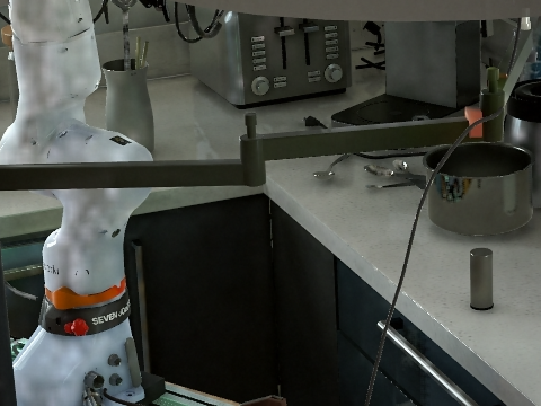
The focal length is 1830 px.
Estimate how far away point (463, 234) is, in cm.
277.9
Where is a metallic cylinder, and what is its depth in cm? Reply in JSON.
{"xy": [485, 284], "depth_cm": 251.9}
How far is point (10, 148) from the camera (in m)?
2.524
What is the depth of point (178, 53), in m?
3.674
